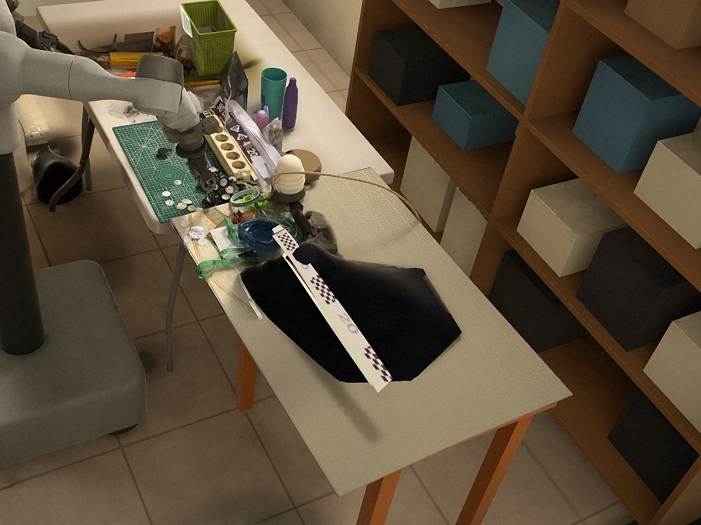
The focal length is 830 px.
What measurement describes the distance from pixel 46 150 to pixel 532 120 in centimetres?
199.7

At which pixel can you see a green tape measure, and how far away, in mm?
(202, 264), 2056 mm

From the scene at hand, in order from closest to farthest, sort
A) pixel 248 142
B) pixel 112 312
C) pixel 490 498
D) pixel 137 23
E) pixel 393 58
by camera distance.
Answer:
1. pixel 490 498
2. pixel 248 142
3. pixel 112 312
4. pixel 137 23
5. pixel 393 58

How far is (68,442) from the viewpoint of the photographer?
8.016 ft

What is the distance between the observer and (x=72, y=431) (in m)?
2.42

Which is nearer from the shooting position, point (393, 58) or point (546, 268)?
point (546, 268)

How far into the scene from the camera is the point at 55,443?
95.31 inches

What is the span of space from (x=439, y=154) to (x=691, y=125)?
916 mm

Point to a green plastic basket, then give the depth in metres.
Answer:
[210,31], 2.721 metres

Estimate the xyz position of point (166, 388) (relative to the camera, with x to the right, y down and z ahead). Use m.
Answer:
(-0.606, 0.415, 2.729)

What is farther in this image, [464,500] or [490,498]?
[464,500]

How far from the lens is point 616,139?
2.37 metres

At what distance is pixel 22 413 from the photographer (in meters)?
2.29

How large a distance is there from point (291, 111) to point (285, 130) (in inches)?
2.84

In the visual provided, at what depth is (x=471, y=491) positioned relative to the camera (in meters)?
2.20

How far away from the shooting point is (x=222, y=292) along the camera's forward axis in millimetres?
2014

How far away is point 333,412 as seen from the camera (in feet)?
5.90

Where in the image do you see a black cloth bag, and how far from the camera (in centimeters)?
(407, 326), 194.0 centimeters

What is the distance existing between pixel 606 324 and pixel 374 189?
0.81 metres

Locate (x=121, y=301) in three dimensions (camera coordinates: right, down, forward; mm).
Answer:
(-820, 141, 2973)
